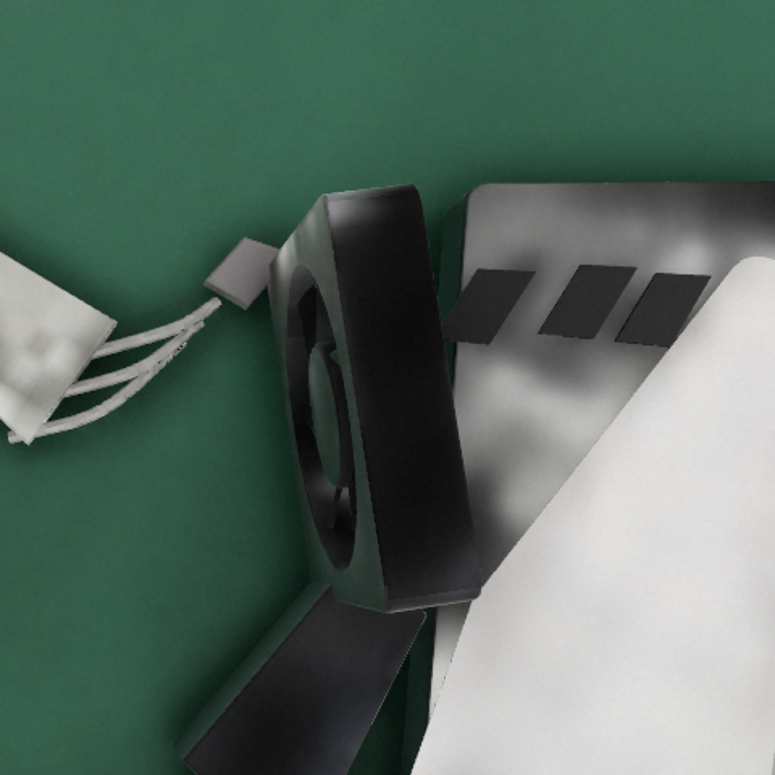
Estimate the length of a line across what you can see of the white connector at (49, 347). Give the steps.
Physical span ≈ 2.8 cm
Endpoints: (24, 442), (65, 290)
Apparent span = √((65 - 24)² + (442 - 290)²) = 157 px
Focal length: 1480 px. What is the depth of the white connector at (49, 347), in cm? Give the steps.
Depth = focal length · physical span / apparent span = 1480 · 2.8 / 157 = 26.4 cm
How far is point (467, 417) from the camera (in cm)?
25.7
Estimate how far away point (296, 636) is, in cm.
24.6
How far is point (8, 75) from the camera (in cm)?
27.5
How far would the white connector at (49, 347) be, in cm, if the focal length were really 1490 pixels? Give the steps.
Depth = focal length · physical span / apparent span = 1490 · 2.8 / 157 = 26.6 cm
